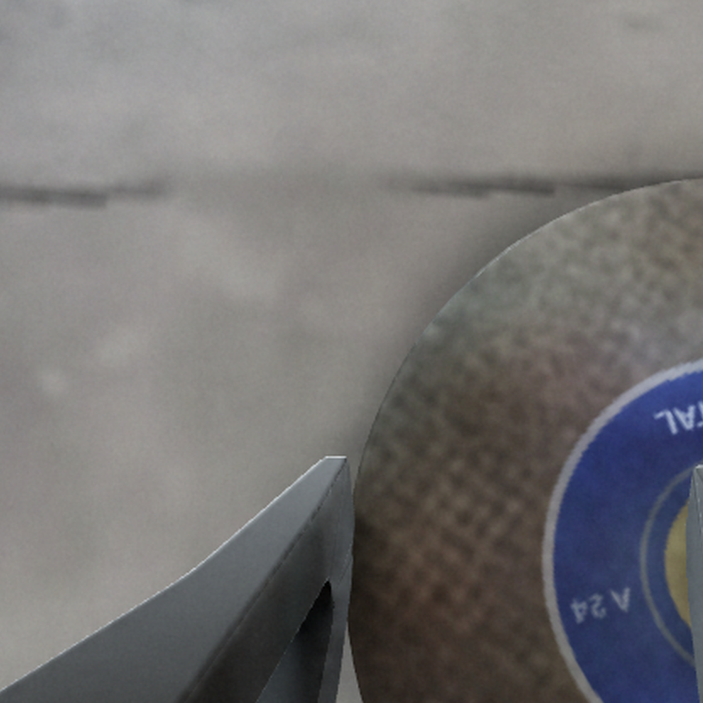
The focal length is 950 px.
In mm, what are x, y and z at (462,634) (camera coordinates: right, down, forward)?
(14, 34, 117)

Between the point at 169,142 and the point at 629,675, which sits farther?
the point at 169,142

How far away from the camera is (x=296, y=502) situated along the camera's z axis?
101 mm

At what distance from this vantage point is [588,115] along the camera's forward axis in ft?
0.480

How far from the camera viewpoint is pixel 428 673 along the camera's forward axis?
4.60 inches

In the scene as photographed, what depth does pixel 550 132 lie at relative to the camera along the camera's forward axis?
5.79 inches

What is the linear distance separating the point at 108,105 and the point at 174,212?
2.3 centimetres

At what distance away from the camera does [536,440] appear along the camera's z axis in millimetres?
119

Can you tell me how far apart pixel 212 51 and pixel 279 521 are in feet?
0.304

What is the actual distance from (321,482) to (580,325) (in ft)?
0.130

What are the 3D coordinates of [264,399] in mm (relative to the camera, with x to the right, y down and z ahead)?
(-13, 7, 147)

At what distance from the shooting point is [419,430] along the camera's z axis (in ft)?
0.400

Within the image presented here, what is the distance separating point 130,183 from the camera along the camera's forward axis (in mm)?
156

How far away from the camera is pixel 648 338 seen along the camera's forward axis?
11.9 cm

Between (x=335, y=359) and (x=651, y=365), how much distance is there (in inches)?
1.94

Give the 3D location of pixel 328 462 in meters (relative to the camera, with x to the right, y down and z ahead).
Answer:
(-0.002, 0.013, 0.113)

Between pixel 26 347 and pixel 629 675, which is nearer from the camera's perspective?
pixel 629 675

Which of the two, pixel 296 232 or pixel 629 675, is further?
pixel 296 232

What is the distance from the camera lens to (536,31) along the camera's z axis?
15.0 centimetres

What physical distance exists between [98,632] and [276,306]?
7.9 cm

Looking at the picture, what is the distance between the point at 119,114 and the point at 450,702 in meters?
0.104
